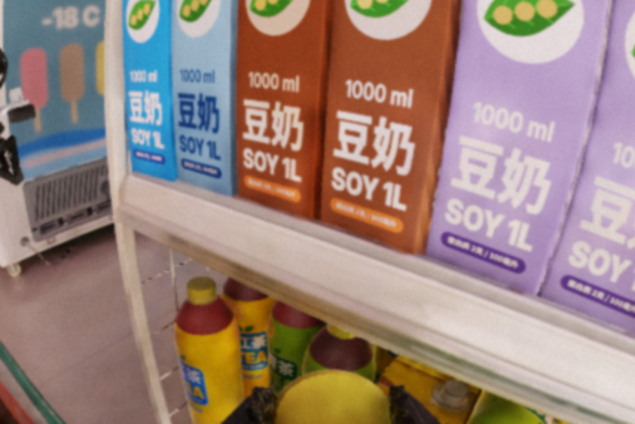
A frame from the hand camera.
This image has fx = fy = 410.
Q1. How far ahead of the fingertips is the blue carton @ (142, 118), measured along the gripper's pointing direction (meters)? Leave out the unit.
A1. 0.234

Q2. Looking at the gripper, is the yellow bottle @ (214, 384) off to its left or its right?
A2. left

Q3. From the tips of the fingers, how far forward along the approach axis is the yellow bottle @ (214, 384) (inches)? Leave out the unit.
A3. 10.2

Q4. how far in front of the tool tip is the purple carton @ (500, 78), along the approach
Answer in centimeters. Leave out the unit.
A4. 9.9

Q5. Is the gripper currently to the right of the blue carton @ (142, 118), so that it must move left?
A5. yes

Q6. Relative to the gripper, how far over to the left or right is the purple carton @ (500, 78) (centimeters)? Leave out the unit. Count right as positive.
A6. 7.2

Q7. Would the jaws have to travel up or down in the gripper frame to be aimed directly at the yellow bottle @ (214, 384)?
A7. down

